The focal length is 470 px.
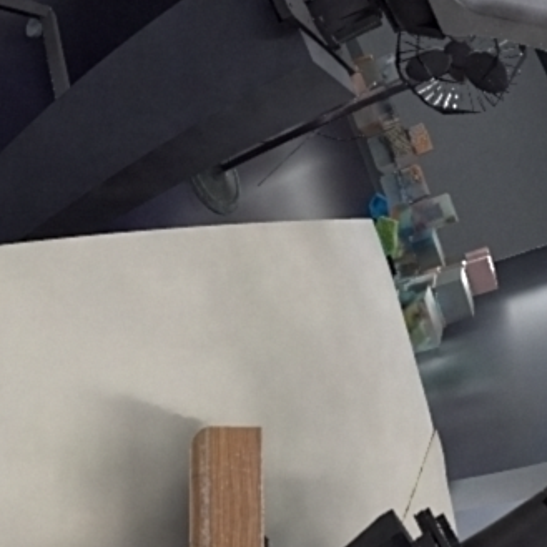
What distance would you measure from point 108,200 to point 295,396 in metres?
0.359

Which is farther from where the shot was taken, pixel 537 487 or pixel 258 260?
pixel 537 487

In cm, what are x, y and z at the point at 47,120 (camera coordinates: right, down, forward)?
(-29.2, -20.1, 53.6)

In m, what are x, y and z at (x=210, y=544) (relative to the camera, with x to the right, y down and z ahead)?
(-0.022, 0.099, 0.150)

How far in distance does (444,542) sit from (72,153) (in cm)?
54.1

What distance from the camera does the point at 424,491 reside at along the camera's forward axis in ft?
2.147

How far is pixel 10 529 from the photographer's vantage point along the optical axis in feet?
0.504

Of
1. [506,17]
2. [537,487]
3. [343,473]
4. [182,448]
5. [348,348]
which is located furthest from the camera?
[537,487]

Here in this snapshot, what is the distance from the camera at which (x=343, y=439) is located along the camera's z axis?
452 mm

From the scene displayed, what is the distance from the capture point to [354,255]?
660 mm

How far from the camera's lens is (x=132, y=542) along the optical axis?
0.204 m

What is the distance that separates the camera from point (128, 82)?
0.468 m

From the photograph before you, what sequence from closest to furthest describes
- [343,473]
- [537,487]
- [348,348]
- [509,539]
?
[509,539] → [343,473] → [348,348] → [537,487]

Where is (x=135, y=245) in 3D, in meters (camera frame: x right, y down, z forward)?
(-0.085, -0.018, 0.280)

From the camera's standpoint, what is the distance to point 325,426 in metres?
0.426

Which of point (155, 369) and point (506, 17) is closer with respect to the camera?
point (155, 369)

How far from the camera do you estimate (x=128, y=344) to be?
0.251 metres

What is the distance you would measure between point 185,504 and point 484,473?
54.41 inches

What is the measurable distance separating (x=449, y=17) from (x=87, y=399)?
1.336ft

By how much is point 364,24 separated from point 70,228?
0.484 metres

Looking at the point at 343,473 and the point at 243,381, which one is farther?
the point at 343,473

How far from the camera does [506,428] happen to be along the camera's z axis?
1549 millimetres

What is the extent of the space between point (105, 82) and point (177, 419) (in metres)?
0.402
